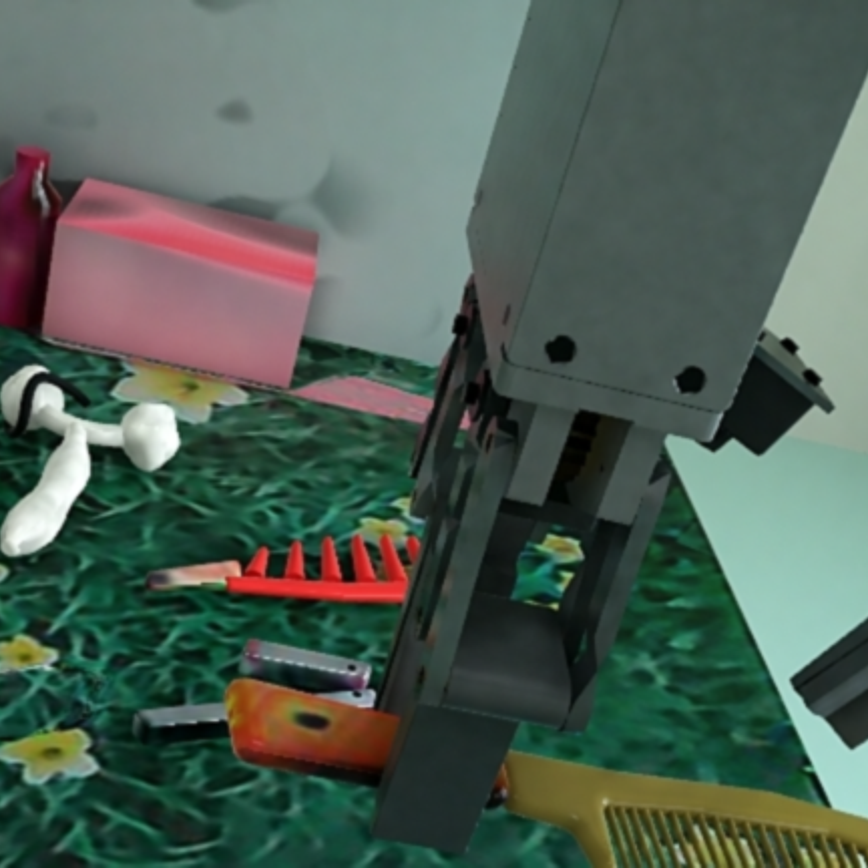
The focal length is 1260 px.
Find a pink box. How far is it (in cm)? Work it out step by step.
Location: (228, 302)
Opposite edges: (52, 254), (307, 309)
Size in the image = √((307 - 52)² + (309 - 254)²) = 261 px
True size ≈ 14.6 cm
Distance = focal length × true size / size in the image = 1260 × 14.6 / 261 = 70.5 cm
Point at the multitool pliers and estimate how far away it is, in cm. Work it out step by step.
Location: (316, 664)
Opposite edges: (241, 654), (365, 685)
Size in the image = √((365 - 241)² + (685 - 654)²) = 128 px
True size ≈ 5.2 cm
Distance = focal length × true size / size in the image = 1260 × 5.2 / 128 = 51.2 cm
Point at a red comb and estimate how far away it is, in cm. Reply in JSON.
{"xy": [390, 589], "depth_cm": 57.8}
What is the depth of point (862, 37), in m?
0.19
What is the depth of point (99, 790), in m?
0.44
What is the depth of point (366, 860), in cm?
44.1
